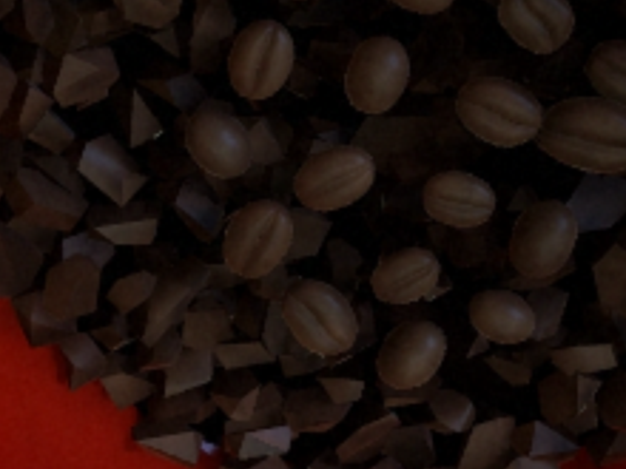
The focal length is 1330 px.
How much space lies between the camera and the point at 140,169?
16.9 cm

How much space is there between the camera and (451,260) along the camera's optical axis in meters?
0.170

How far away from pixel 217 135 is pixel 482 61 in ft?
0.106

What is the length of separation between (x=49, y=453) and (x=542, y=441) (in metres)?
0.066

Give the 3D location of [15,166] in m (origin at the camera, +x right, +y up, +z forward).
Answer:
(-0.037, 0.008, 0.164)

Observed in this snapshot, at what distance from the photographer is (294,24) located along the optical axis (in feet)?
0.522

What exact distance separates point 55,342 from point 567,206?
0.222 ft

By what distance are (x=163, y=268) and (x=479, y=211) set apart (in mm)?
43

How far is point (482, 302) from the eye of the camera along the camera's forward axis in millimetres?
165

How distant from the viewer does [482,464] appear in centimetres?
18.4

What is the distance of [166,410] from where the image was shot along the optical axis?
0.177 meters

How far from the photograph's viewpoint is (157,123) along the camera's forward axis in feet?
0.542

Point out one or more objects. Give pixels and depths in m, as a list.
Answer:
- coffee bean [547,254]: 0.159 m

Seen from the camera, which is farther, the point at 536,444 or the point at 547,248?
the point at 536,444

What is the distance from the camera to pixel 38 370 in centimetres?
17.1

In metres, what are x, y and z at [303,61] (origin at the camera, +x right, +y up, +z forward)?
(-0.001, 0.021, 0.161)
